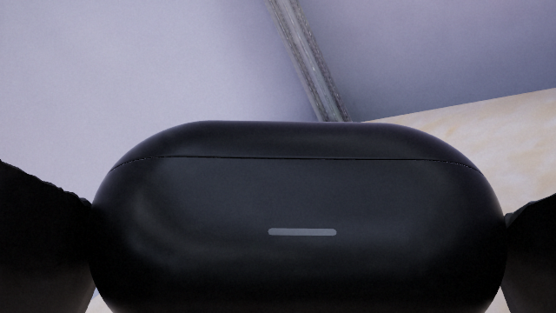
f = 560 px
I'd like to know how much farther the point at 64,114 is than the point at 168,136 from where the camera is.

Depth difference is 409 mm.

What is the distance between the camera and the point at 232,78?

It's about 624 mm away.

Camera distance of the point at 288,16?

Its depth is about 642 mm.

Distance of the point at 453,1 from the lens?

It's roughly 527 mm from the lens.

